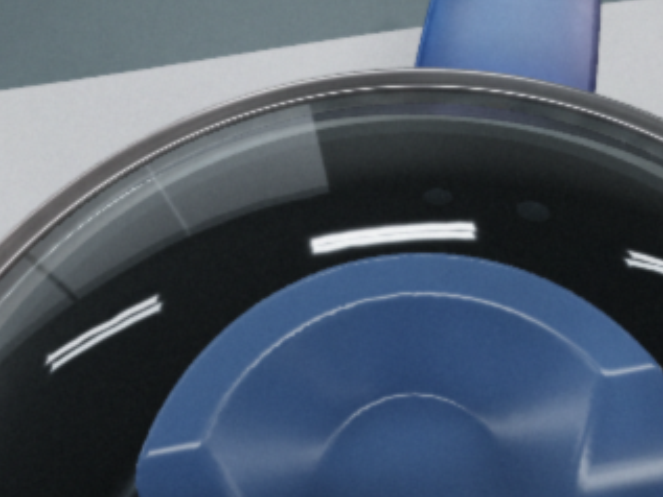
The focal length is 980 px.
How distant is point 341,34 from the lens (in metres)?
1.248

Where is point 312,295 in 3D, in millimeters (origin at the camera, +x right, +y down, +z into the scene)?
(-2, 5, 110)

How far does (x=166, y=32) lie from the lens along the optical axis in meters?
1.264

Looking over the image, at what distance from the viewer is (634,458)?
10.5cm

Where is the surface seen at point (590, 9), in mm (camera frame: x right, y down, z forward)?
(52, -48, 194)

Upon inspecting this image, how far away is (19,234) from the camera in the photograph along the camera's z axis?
164 mm

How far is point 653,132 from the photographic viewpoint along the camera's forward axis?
0.544 feet

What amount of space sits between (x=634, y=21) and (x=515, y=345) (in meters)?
0.213

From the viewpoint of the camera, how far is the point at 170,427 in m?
0.104

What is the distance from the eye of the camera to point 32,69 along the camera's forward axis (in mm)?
1248

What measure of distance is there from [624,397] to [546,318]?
12mm

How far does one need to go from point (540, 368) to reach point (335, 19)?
119.2 cm

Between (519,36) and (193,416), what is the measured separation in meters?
0.121

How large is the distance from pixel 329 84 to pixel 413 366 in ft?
0.248

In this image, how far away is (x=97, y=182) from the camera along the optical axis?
0.168m

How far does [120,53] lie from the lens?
4.109 feet

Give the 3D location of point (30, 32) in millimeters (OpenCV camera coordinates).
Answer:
(-383, -277, 1276)
